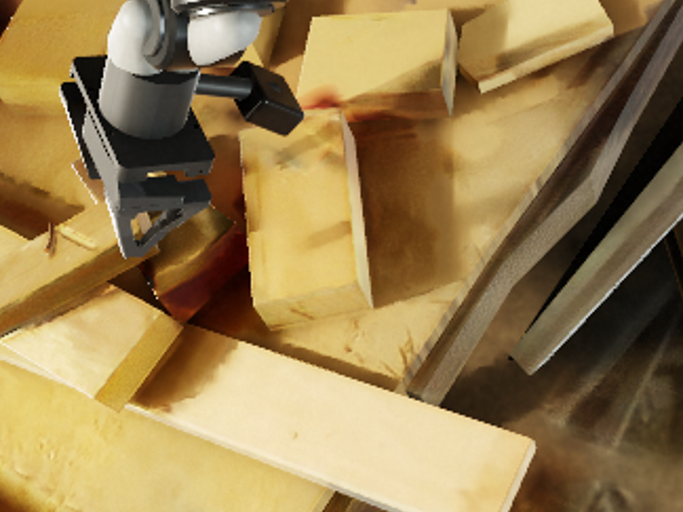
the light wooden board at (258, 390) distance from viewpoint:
938 mm
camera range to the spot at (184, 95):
835 mm
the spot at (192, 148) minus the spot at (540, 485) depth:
-826 mm
